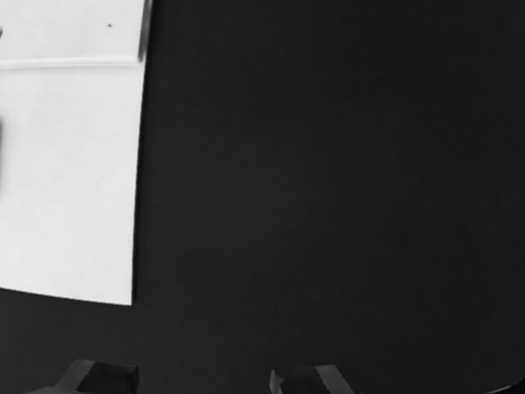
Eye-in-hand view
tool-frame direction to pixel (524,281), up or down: Down
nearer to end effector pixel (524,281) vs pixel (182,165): Pixel (182,165)
